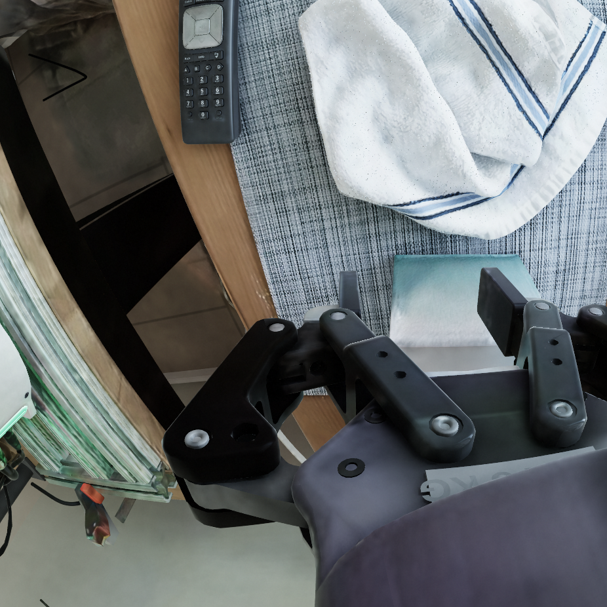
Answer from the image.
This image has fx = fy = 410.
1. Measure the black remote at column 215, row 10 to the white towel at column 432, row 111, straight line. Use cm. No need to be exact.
They're about 18 cm apart.
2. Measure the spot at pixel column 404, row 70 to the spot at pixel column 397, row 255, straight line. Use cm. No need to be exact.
They're about 16 cm apart.
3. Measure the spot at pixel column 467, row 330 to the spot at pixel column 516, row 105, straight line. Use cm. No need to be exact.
They're about 16 cm apart.
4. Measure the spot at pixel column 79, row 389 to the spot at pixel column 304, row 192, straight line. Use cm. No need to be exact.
They're about 29 cm apart.
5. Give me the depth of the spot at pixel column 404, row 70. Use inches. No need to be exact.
I'd estimate 9 in.
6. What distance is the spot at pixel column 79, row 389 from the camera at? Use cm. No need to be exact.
It's roughly 36 cm from the lens.
